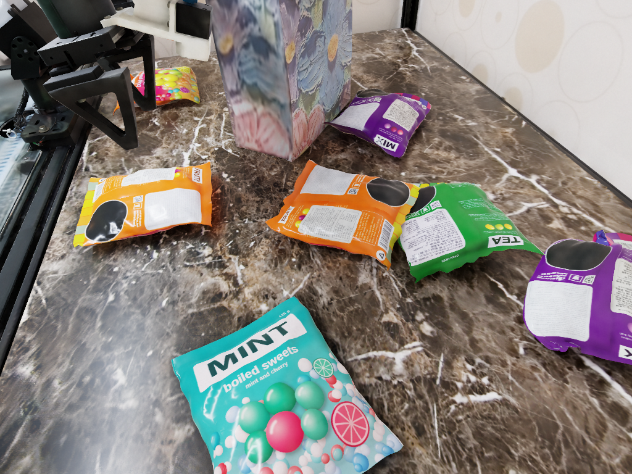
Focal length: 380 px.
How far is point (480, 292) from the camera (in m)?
0.39
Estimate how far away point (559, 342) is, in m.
0.31
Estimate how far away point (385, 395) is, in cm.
32.0
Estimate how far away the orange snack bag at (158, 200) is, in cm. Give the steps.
Physical size ~ 16.0 cm
Endpoints: (80, 212), (211, 193)
Size in the image = sqrt((211 - 80)**2 + (212 - 193)**2) = 132 px
Distance = focal length * physical size / size in the image = 380 * 16.0 / 132 = 46.1 cm
